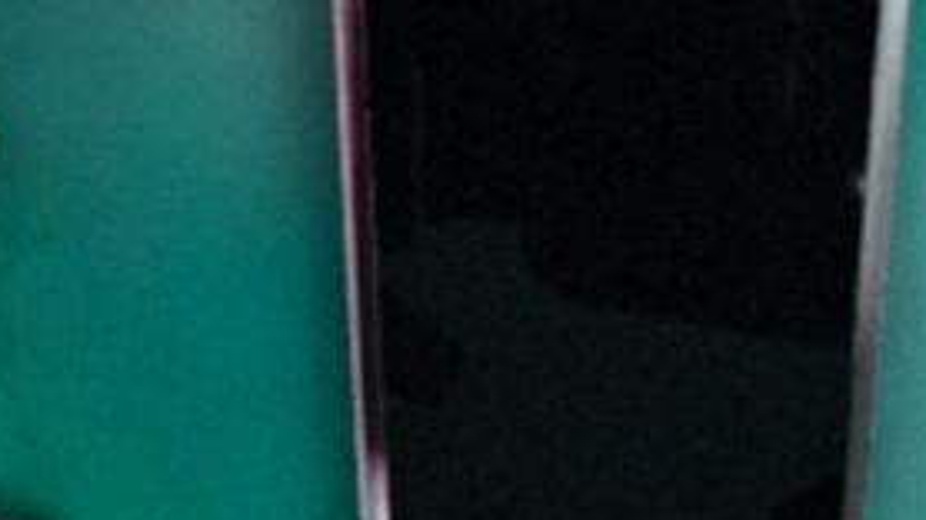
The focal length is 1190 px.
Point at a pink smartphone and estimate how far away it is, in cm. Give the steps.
Pixel: (687, 348)
Edges: (349, 278), (886, 278)
Span in pixels = 886 - 349 = 537 px
Actual span ~ 7.6 cm
Distance from the camera = focal length * actual span / span in pixels = 1190 * 7.6 / 537 = 16.8 cm
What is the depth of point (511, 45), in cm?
15.8
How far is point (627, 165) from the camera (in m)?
0.16
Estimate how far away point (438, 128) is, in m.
0.16
